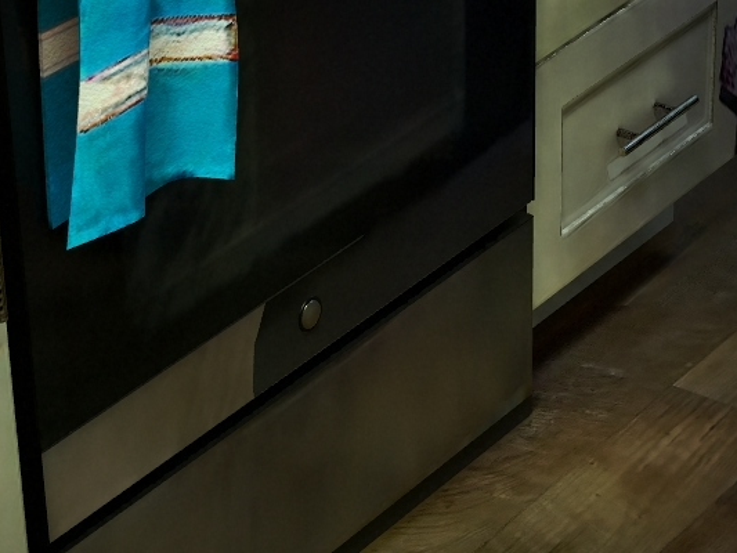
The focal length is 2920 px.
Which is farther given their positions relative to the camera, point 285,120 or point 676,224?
point 676,224

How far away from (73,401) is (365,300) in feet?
1.386

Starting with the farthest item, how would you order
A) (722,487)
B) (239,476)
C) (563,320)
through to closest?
(563,320) → (722,487) → (239,476)

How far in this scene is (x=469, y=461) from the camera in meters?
3.062

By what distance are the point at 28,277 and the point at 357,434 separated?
575mm

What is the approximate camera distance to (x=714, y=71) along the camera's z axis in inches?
129.78

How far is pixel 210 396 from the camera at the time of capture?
262.5cm

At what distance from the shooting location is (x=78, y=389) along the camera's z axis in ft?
8.071

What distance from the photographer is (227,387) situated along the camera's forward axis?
264.3cm

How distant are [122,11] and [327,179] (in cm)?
47.0

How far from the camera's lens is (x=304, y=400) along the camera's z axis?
108.42 inches

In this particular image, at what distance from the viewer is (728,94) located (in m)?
3.341

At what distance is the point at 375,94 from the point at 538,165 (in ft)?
1.199

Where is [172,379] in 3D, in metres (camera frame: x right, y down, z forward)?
(-0.172, 0.091, 2.568)

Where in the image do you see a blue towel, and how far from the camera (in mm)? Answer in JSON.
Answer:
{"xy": [144, 104], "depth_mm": 2287}

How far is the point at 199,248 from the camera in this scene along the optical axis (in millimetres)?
2547

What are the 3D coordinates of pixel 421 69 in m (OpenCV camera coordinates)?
(0.050, -0.195, 2.759)

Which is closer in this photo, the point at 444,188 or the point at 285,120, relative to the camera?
the point at 285,120
